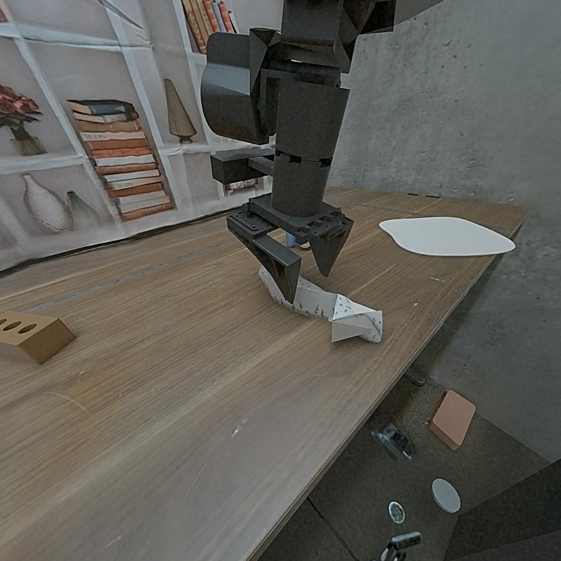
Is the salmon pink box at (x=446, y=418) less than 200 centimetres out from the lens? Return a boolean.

True

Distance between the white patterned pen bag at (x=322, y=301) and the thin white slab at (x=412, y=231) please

It's about 37.8 centimetres.

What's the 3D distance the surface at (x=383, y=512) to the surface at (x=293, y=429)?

About 91.1 centimetres apart.

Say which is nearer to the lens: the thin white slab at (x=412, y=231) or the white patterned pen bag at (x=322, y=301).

The white patterned pen bag is nearer.

